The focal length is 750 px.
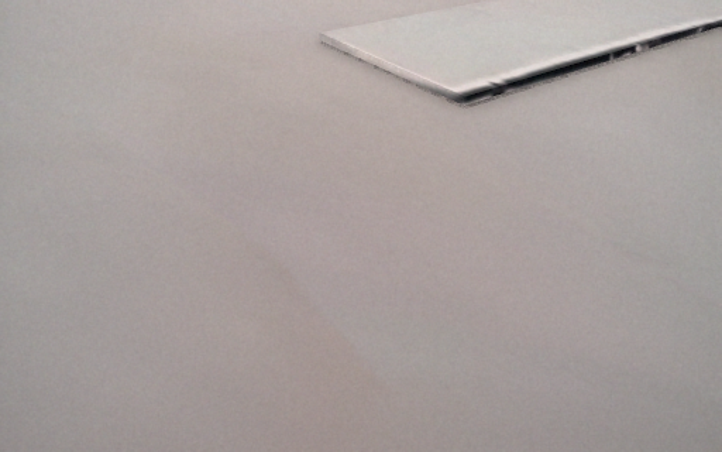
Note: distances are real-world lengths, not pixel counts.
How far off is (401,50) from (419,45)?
1.2cm

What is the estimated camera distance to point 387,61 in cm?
34.2

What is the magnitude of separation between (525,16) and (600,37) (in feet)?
0.161

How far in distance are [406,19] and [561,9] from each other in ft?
0.316

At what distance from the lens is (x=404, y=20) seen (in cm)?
40.2

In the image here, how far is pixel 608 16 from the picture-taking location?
42.1 centimetres

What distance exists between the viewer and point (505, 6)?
0.434m

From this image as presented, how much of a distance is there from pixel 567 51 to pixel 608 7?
3.85 inches

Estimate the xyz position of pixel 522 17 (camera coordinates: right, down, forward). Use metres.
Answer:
(0.089, -0.115, 0.413)

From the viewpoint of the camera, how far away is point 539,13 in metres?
0.422

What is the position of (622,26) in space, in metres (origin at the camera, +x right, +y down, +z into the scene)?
(0.142, -0.108, 0.404)

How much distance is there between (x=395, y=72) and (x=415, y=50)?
0.087 ft

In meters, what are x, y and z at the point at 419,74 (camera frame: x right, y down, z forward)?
(0.026, -0.067, 0.328)

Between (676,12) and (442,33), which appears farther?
(676,12)

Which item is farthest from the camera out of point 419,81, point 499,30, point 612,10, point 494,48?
point 612,10

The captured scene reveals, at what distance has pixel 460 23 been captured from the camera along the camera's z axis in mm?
400

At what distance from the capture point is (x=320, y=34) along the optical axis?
378mm

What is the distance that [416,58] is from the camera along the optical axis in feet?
1.136

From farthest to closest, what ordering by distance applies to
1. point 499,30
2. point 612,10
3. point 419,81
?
point 612,10 > point 499,30 > point 419,81

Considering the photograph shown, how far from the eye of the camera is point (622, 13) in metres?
0.427

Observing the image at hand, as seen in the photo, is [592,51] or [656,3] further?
[656,3]

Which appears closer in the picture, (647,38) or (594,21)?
(647,38)

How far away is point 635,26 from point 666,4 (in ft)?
0.195
